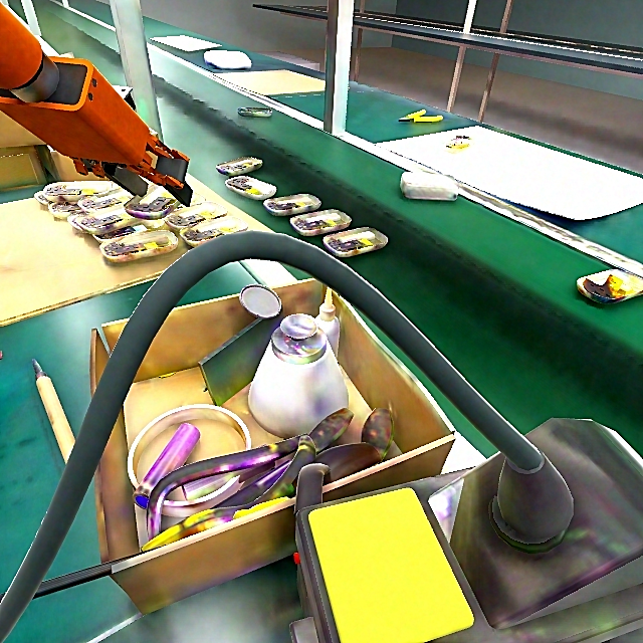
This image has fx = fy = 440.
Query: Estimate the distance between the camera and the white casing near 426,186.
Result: 0.723 m
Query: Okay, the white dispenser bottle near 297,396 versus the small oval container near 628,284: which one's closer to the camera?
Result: the white dispenser bottle
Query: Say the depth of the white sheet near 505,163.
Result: 0.900 m
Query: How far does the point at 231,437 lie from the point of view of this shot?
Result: 0.333 m
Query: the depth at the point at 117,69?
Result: 1.526 m
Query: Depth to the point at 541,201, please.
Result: 0.733 m
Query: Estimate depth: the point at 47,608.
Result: 0.242 m
